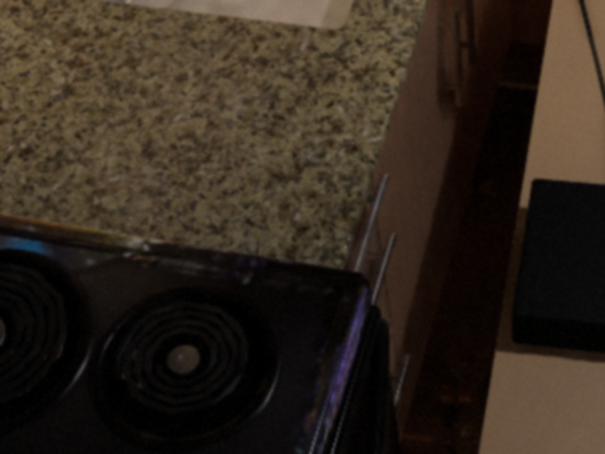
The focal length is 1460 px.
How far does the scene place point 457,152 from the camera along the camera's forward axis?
2.42m

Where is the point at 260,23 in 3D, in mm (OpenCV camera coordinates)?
(-53, -260, 1877)

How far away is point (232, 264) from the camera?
1.58 m

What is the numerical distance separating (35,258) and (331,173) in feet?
1.16

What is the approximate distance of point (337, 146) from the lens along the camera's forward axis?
1.74 meters

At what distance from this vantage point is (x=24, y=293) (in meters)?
1.58

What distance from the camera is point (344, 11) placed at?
2083mm

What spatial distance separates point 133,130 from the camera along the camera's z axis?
1.79 metres

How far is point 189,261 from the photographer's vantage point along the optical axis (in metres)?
1.59

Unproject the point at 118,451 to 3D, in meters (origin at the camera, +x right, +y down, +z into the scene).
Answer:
(-0.182, 0.222, 1.460)

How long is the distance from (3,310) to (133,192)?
0.22m

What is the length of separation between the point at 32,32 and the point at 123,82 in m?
0.16

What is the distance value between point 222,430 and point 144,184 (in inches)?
15.47

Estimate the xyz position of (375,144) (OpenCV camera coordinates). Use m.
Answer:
(0.087, -0.097, 1.731)

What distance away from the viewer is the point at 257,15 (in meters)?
2.10

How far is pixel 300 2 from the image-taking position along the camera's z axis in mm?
2109

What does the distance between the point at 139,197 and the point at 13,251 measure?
0.17 meters

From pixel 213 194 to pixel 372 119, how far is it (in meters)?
0.21
